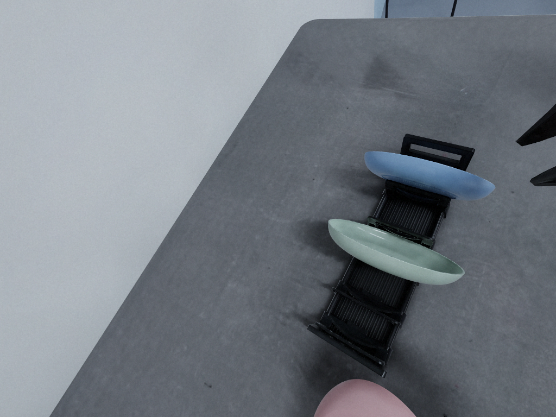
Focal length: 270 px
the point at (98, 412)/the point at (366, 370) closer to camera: the point at (366, 370)
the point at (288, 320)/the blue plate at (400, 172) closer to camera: the blue plate at (400, 172)
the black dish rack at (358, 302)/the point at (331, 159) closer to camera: the black dish rack at (358, 302)
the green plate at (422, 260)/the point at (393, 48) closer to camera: the green plate at (422, 260)
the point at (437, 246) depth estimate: 19.2in
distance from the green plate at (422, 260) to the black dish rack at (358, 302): 5.4in
